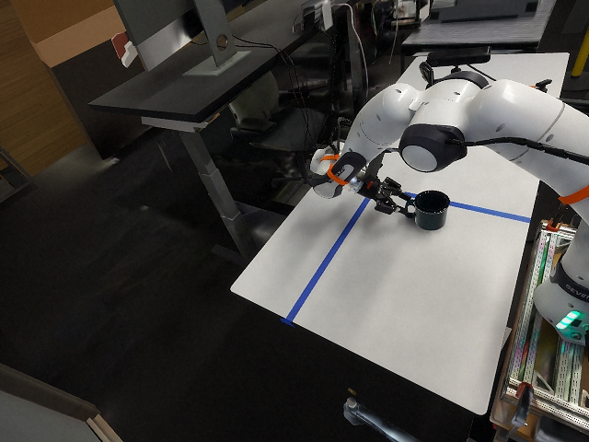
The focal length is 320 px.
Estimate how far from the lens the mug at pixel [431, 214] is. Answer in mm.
986 millimeters.
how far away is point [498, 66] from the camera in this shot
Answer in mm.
1689 millimeters.
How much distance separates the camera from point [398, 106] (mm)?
628 millimeters.
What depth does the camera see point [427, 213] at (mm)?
987 millimeters.
